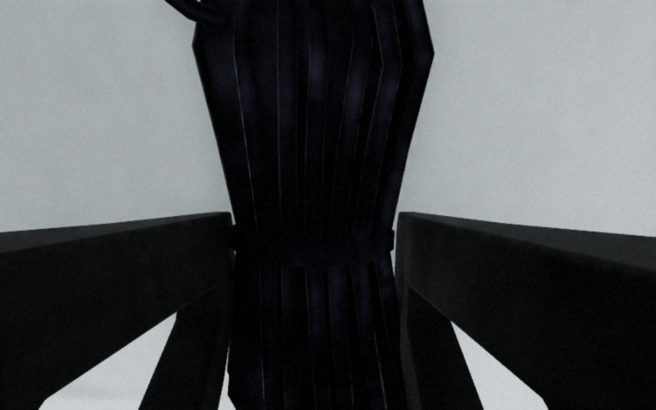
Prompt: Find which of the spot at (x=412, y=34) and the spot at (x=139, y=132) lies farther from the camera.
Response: The spot at (x=139, y=132)

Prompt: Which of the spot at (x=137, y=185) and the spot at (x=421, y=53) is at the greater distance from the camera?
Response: The spot at (x=137, y=185)

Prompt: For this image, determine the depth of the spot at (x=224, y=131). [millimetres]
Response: Approx. 80mm

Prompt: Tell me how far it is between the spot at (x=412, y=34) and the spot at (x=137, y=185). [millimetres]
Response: Approx. 74mm

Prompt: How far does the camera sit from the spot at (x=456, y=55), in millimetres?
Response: Approx. 112mm

